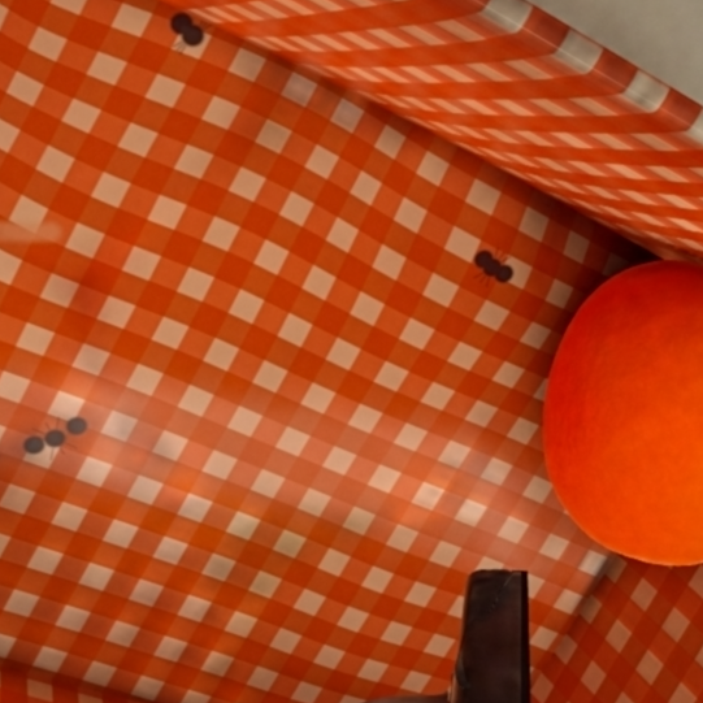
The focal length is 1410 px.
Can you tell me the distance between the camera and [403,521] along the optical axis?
0.287 m

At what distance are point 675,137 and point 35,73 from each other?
11.2 centimetres

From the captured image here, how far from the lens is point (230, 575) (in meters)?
0.284

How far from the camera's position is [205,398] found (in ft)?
0.875

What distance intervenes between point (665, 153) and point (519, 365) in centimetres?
9.8

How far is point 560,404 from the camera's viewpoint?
25.0cm

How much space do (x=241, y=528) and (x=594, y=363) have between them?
3.20 inches

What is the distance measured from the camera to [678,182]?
0.196 meters

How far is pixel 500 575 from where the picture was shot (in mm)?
157

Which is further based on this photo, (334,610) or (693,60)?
(334,610)

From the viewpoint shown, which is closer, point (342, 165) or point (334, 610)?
point (342, 165)

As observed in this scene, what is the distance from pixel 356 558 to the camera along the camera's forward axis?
0.288m

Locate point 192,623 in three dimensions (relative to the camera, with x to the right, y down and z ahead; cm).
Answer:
(-3.2, 5.4, 28.8)

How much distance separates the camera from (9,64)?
232mm

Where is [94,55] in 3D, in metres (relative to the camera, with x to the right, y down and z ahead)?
(-0.042, -0.049, 0.235)

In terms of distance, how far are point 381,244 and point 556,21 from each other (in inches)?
4.10

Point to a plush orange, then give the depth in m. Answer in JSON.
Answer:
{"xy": [688, 402], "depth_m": 0.233}
